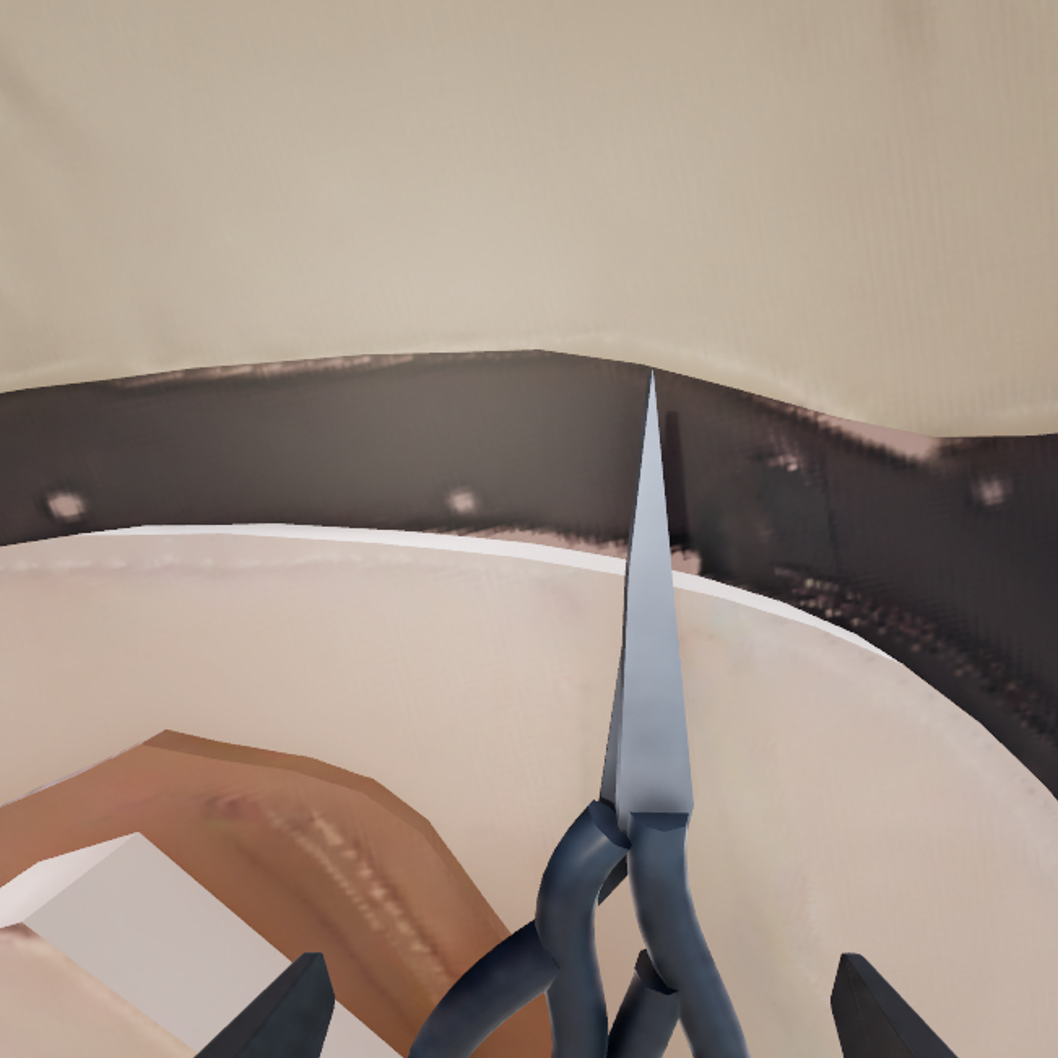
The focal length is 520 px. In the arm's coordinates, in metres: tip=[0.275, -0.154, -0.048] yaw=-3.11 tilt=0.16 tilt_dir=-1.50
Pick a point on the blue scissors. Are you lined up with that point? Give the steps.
Blue scissors: at (647, 745)
Spot straight below the gripper: (587, 849)
Gap right in the image ~ 0.014 m
Gap up in the image ~ 0.023 m
Image right, in the arm's axes = (cos(yaw), sin(yaw)) = (cos(-3.11), sin(-3.11)) = (-1.000, -0.032)
Image up, in the arm's axes = (-sin(yaw), cos(yaw)) = (0.032, -1.000)
Move = gap right * image right + gap up * image up = 0.014 * (-1.000, -0.032) + 0.023 * (0.032, -1.000) = (-0.013, -0.023) m
New position = tip + move = (0.275, -0.154) + (-0.013, -0.023) = (0.262, -0.177) m
Distance to move = sqrt((-0.013)**2 + (-0.023)**2) = 0.026 m
Lined up (within 0.02 m)? 0.026 >= 0.02, so no
